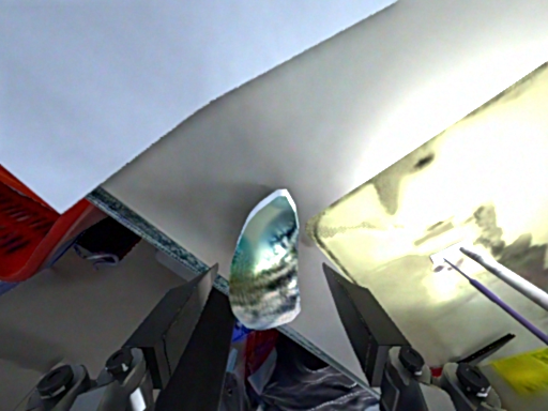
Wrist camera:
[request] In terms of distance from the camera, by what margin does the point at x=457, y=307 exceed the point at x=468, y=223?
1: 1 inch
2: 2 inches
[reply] 2
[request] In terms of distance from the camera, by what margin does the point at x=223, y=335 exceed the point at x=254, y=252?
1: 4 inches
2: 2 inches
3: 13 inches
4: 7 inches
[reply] 3
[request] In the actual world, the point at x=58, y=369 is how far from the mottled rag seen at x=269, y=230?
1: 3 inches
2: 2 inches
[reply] 1
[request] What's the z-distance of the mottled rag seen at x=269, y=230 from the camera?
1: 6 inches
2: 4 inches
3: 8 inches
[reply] 2
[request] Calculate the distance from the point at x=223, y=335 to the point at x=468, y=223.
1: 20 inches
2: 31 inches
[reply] 1
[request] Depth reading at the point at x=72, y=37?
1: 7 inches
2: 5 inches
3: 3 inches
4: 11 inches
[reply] 3
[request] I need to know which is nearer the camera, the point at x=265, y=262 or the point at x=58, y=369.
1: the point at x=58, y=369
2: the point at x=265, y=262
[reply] 1
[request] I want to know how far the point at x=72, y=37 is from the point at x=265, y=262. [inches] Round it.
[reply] 6 inches
